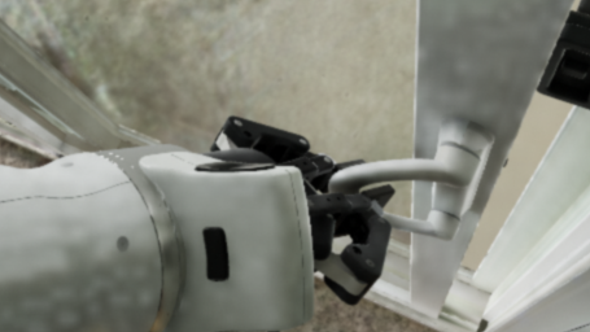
Say which is more distant from the camera: the spot at pixel column 253, row 241 or the spot at pixel column 486, row 300. Answer in a sentence.
That would be the spot at pixel column 486, row 300.

Distance of the spot at pixel column 370, row 306 from the lens? (in mm) Tell me briefly.
Roughly 1417 mm from the viewpoint.

Is the spot at pixel column 442, row 9 in front of the spot at pixel column 46, row 274, as seen from the camera? Write 1 for yes and 0 for no.
0

How far is the spot at pixel column 191, row 297 to the spot at pixel column 253, row 241? (in mm) Answer in a sentence.
The distance is about 38 mm.

